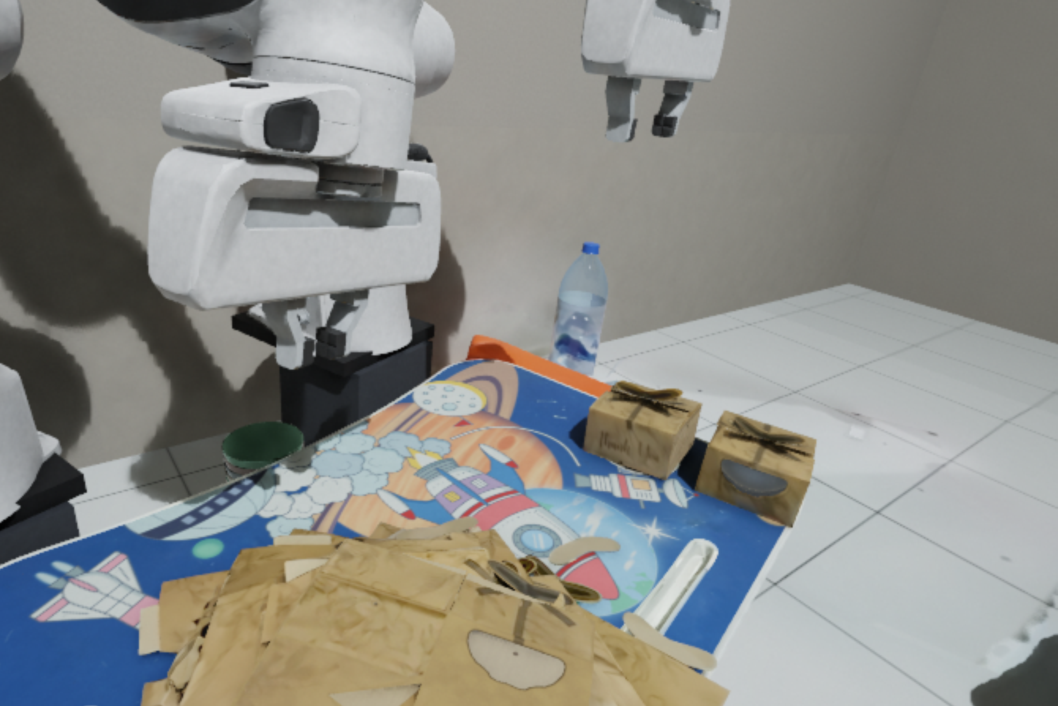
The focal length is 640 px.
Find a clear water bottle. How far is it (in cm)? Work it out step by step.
Position in the image: (572, 308)
Endpoints: (555, 308), (602, 317)
Size in the image = sqrt((602 - 555)^2 + (317 - 308)^2) = 48 px
Actual size ≈ 9.0 cm
Distance from the camera = focal length * actual size / size in the image = 640 * 9.0 / 48 = 120.0 cm
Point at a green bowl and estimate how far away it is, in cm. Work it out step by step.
Position in the image: (237, 449)
Endpoints: (225, 456), (300, 431)
Size in the image = sqrt((300 - 225)^2 + (456 - 431)^2) = 79 px
Actual size ≈ 7.7 cm
Distance from the camera = focal length * actual size / size in the image = 640 * 7.7 / 79 = 62.4 cm
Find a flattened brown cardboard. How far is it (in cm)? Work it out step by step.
Position in the image: (525, 687)
Endpoints: (260, 658), (588, 705)
Size in the image = sqrt((588 - 260)^2 + (705 - 658)^2) = 331 px
Actual size ≈ 16.5 cm
Distance from the camera = focal length * actual size / size in the image = 640 * 16.5 / 331 = 31.9 cm
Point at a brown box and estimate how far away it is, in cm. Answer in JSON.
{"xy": [739, 466], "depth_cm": 54.2}
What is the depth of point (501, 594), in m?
0.382
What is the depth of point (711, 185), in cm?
159.1
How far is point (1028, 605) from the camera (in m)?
0.853
